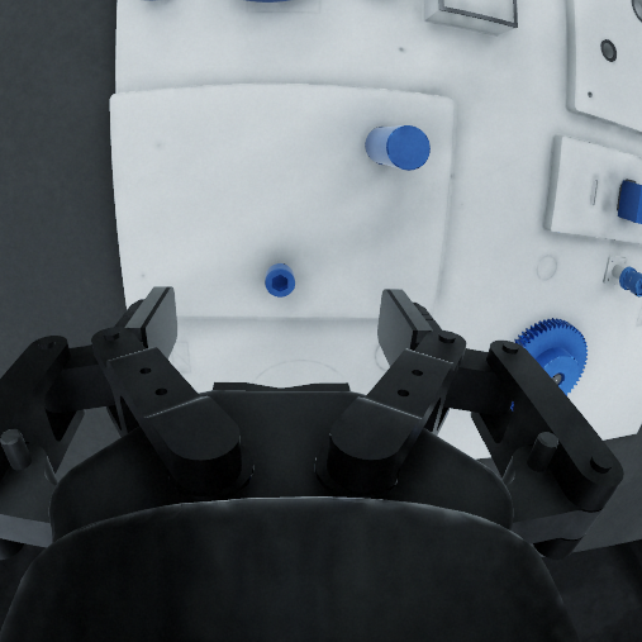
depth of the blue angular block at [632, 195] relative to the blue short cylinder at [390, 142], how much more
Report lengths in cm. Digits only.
4.6

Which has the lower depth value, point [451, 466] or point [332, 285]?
point [451, 466]

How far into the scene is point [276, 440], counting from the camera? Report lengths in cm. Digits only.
7.5

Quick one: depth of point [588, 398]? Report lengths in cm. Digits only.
25.8

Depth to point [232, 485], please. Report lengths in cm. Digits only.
6.3

